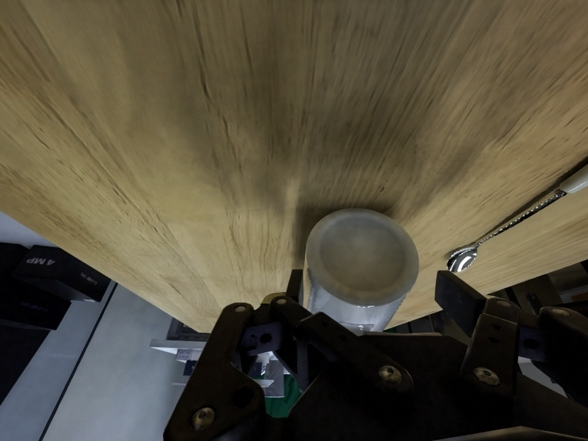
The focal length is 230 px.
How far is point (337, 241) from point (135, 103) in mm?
125

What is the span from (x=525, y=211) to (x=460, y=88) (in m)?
0.116

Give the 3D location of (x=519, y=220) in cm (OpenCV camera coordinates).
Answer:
(15.9, 0.0, 15.7)

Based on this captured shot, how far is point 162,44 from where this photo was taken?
0.286 ft

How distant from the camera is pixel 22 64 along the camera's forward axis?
0.318 ft

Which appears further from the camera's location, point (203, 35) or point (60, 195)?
point (60, 195)

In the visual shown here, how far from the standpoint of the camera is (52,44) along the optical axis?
9.0cm

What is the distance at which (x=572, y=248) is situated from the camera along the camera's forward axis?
0.198 metres

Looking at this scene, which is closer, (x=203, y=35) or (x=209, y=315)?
(x=203, y=35)

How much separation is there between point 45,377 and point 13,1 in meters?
1.245

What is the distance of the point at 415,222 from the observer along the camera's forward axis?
175 millimetres

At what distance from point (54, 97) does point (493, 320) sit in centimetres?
20.1

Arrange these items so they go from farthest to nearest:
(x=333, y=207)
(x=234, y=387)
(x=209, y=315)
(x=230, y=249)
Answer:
(x=209, y=315) > (x=230, y=249) > (x=333, y=207) > (x=234, y=387)

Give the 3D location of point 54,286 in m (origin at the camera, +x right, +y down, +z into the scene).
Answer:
(-0.573, 0.159, 0.591)

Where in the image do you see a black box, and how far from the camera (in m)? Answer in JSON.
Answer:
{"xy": [22, 301], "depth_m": 0.590}

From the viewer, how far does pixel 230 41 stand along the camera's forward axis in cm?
8.5

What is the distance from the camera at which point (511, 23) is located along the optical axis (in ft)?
0.243

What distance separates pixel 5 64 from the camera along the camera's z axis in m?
0.097
